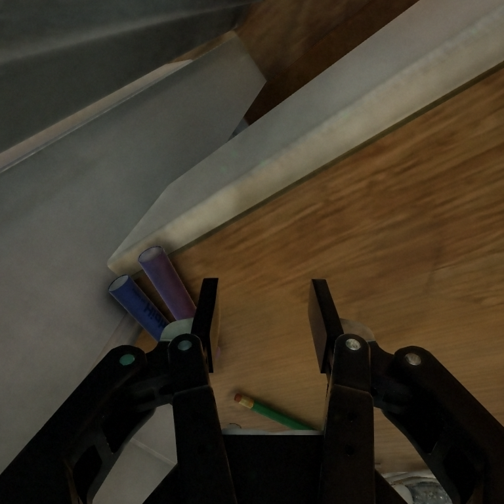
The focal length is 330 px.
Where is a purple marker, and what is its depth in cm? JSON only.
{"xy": [147, 258], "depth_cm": 22.4}
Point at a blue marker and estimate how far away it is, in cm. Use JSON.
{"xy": [133, 292], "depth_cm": 25.4}
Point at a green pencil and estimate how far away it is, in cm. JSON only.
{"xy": [273, 415], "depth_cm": 34.7}
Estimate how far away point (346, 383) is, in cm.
10.0
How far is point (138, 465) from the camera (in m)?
0.348
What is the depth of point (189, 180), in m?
0.302
